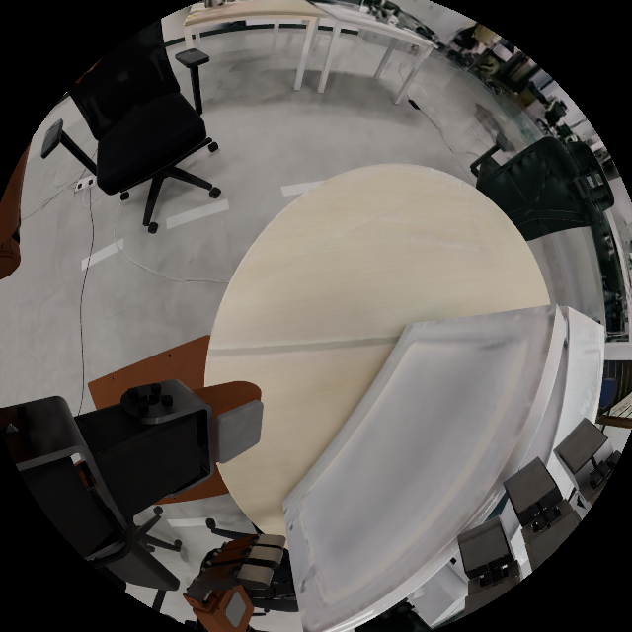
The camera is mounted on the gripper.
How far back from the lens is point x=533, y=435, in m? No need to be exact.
It's 0.10 metres away.
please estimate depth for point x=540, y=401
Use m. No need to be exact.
The camera is 0.10 metres from point x=540, y=401.
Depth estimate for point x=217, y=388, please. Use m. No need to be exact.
Close to 0.08 metres.
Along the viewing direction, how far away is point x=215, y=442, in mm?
Around 68 millimetres.
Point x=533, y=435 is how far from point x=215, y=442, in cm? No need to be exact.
It comes to 20 centimetres.
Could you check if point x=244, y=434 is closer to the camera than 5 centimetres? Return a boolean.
false
